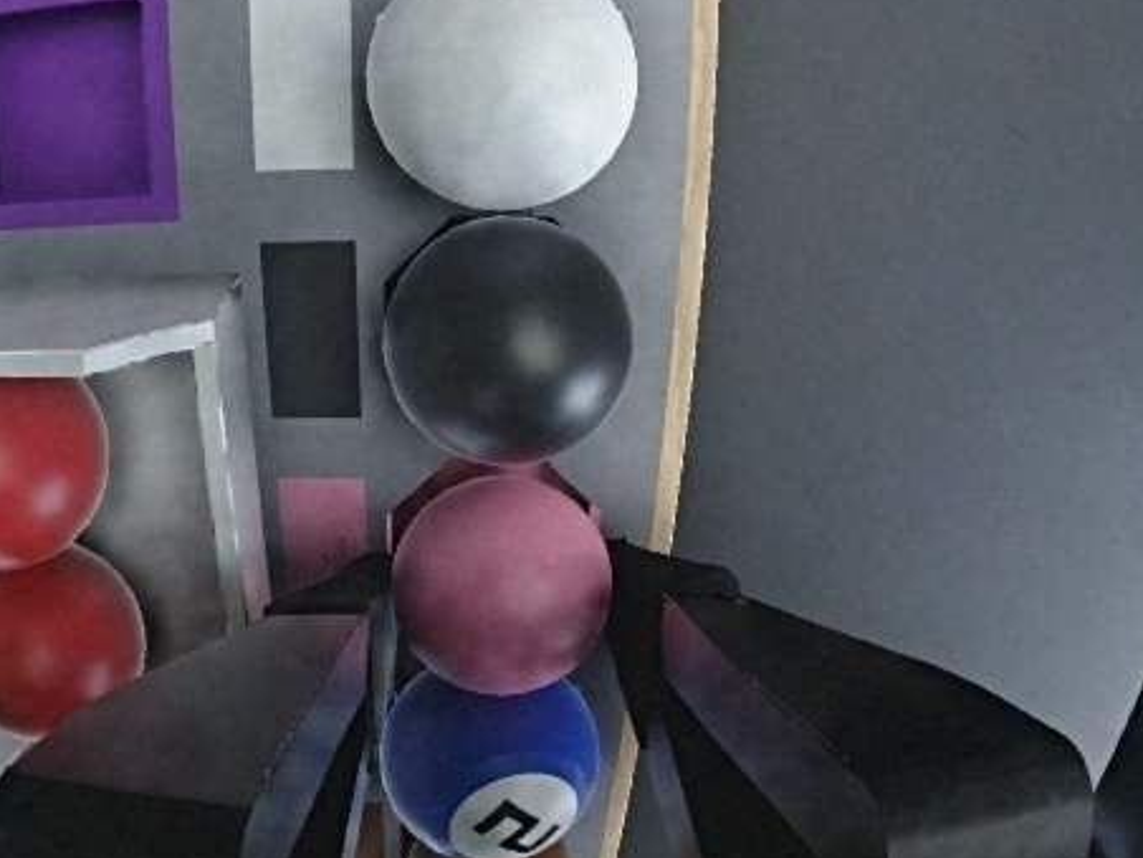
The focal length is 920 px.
Jaw opening for the black ball seen at <471, 322>?
Answer:
28mm
How far off is the red ball seen at <41, 464> from whoever took this picture?
1. 99mm
2. 193mm
3. 51mm
Answer:
1.
how far away is the black ball seen at <471, 322> from the camera in this shot
1. 358mm
2. 95mm
3. 696mm
4. 185mm
Answer:
2.
